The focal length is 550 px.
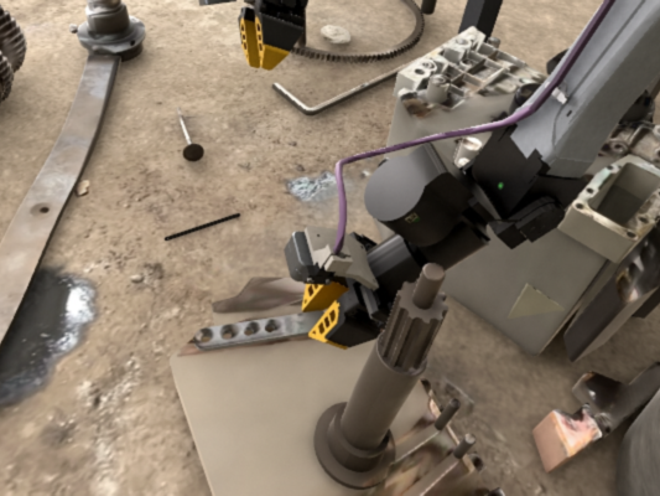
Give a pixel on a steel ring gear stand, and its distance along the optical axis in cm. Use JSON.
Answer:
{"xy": [385, 53], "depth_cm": 119.1}

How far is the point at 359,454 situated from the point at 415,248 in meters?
0.207

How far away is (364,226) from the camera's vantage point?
874 mm

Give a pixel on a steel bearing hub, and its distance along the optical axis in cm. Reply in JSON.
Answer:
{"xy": [105, 34], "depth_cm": 105.2}

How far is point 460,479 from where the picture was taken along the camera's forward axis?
1.866 ft

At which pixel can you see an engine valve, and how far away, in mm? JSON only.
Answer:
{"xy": [192, 150], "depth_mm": 915}

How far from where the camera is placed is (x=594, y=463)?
66.2cm

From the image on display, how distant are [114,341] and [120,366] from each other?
3.8cm

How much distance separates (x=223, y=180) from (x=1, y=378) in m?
0.431

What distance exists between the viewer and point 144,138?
3.139ft

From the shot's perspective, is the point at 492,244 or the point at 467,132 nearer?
the point at 467,132

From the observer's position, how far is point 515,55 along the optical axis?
4.165 feet

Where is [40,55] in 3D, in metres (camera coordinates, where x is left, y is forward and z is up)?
(0.580, 1.086, 0.385)

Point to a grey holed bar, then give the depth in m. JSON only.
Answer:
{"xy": [286, 326], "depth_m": 0.568}

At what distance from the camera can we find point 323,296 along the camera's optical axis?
568mm

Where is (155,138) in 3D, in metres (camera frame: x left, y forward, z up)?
(0.307, 0.960, 0.193)

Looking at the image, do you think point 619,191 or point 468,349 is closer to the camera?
point 619,191

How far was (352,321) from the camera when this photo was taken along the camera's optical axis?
51.8cm

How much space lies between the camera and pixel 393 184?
1.441 feet

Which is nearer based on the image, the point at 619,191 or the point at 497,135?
the point at 497,135

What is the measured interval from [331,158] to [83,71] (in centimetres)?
50.6
